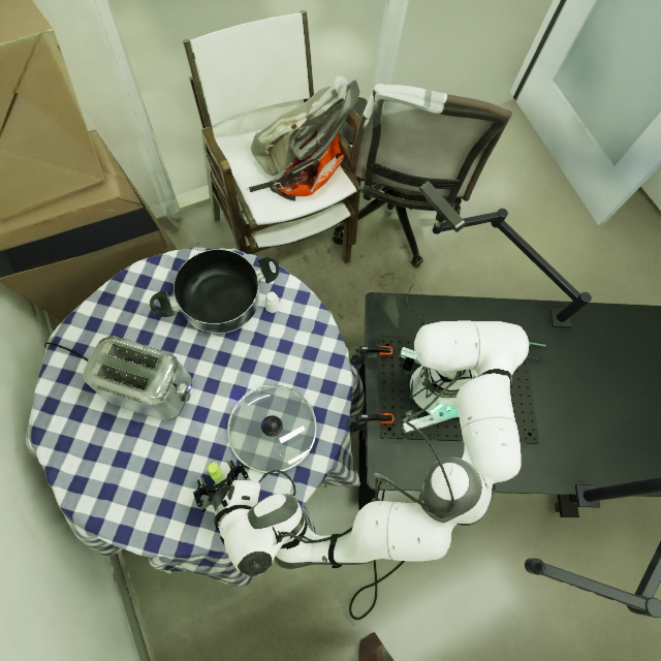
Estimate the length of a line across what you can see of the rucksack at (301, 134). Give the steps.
Actual size ≈ 21.0 cm
Edge pixels: (276, 118), (325, 150)
Apparent size = sqrt((325 - 276)^2 + (150 - 118)^2) = 59 px
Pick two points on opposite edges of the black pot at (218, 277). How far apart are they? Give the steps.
Actual size ≈ 25.7 cm
Edge pixels: (206, 332), (220, 249)
Apparent size = sqrt((220 - 206)^2 + (332 - 249)^2) = 84 px
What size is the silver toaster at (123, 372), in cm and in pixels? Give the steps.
Actual size ≈ 27.6 cm
Edge pixels: (87, 360), (190, 395)
Apparent size = sqrt((190 - 87)^2 + (395 - 360)^2) = 109 px
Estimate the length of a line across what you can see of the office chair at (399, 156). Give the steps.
Actual size ≈ 49.5 cm
Edge pixels: (356, 134), (471, 193)
Apparent size = sqrt((471 - 356)^2 + (193 - 134)^2) = 129 px
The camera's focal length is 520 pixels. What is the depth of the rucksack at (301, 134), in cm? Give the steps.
Depth = focal length * actual size / apparent size = 520 * 21.0 / 59 = 185.1 cm
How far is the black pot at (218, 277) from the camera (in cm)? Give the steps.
Depth = focal length * actual size / apparent size = 520 * 25.7 / 84 = 159.1 cm
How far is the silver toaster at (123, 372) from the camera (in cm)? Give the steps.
Depth = focal length * actual size / apparent size = 520 * 27.6 / 109 = 131.7 cm
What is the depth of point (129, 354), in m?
1.362
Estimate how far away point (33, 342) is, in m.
2.041
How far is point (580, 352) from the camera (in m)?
1.615
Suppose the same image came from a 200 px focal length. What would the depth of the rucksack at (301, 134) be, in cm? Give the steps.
Depth = focal length * actual size / apparent size = 200 * 21.0 / 59 = 71.2 cm
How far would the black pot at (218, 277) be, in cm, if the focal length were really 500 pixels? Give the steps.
Depth = focal length * actual size / apparent size = 500 * 25.7 / 84 = 153.0 cm
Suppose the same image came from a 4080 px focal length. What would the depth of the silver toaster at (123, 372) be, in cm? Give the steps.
Depth = focal length * actual size / apparent size = 4080 * 27.6 / 109 = 1033.1 cm
